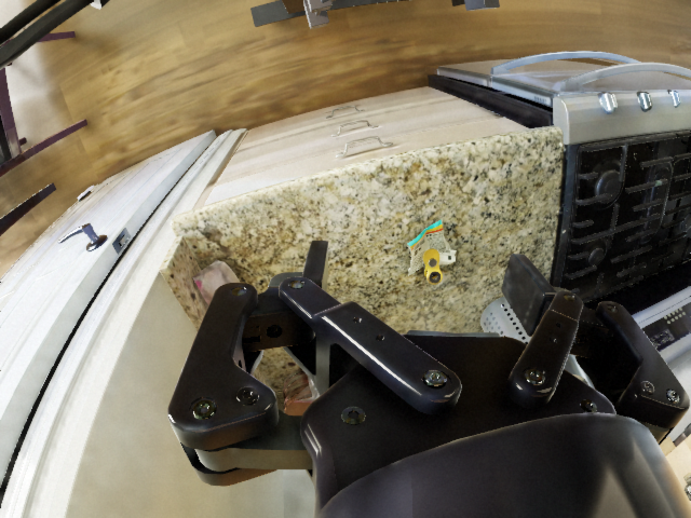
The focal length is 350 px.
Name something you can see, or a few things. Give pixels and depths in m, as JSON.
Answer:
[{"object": "oven door", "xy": [513, 66], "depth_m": 0.787}, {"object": "white door", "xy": [28, 343], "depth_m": 0.358}, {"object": "stove grate", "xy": [628, 281], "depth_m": 0.790}]

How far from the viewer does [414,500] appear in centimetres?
3.7

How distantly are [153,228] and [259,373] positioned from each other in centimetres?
42.2

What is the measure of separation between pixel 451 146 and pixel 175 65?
1197mm

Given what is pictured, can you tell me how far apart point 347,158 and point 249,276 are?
11.78 inches

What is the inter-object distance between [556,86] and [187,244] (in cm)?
82.1

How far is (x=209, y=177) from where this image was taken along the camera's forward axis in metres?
0.865

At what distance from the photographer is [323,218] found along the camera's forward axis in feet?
2.005

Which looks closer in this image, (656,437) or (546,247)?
(656,437)

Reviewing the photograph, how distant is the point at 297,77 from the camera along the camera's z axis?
1255 mm

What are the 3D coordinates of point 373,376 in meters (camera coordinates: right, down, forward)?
(0.007, 0.028, 0.082)

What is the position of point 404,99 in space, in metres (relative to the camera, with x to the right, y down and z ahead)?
(0.189, -0.511, 1.043)

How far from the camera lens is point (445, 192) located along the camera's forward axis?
1.988 feet

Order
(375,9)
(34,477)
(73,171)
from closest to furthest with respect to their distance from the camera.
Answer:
(34,477) < (375,9) < (73,171)

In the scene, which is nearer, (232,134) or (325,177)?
(325,177)

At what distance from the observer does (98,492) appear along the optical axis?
9.72 inches

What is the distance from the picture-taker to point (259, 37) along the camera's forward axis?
114.5 centimetres

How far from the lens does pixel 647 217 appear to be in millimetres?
669
